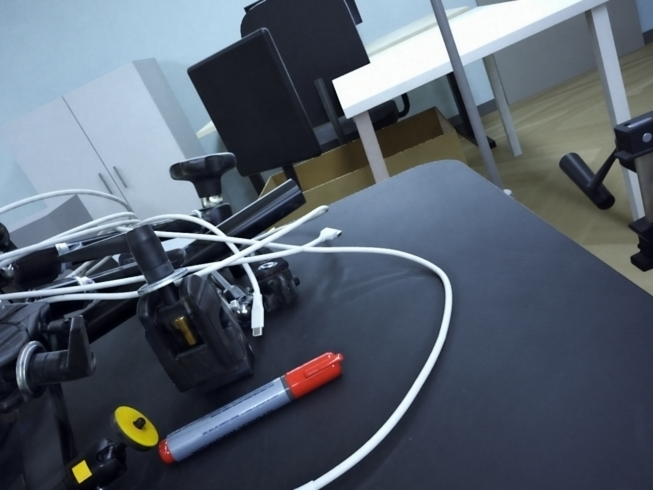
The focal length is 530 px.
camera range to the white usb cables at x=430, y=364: 31.7 centimetres.
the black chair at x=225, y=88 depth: 177.8 centimetres.
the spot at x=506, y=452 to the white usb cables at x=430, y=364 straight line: 7.7 centimetres.
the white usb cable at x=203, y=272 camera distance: 38.9 centimetres.
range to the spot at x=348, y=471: 27.9 centimetres.
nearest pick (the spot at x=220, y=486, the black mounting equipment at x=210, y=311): The spot at x=220, y=486.
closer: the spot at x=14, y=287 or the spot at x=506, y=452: The spot at x=506, y=452.
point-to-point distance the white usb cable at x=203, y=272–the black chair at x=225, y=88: 151.4 centimetres.
